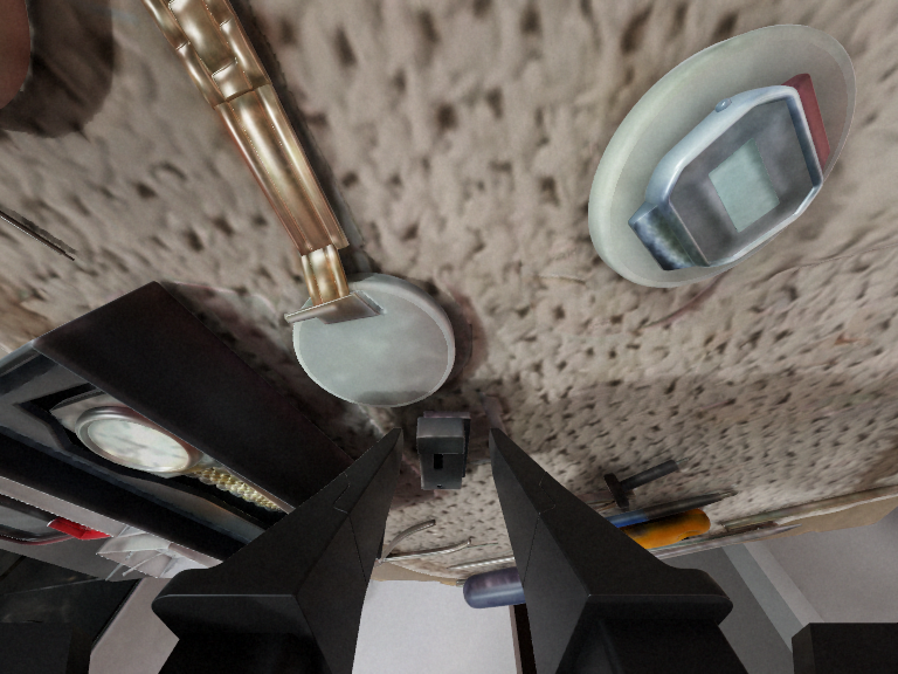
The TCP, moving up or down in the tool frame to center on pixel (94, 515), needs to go 12 cm down.
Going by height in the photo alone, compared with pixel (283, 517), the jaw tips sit higher.
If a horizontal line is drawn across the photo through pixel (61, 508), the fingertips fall above it.
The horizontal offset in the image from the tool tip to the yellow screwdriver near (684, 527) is 16 cm to the right.
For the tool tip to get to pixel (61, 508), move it 28 cm to the left, 10 cm down and 3 cm forward.
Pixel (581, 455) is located 9 cm from the end effector's fingertips.
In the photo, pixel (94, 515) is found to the left of the gripper.
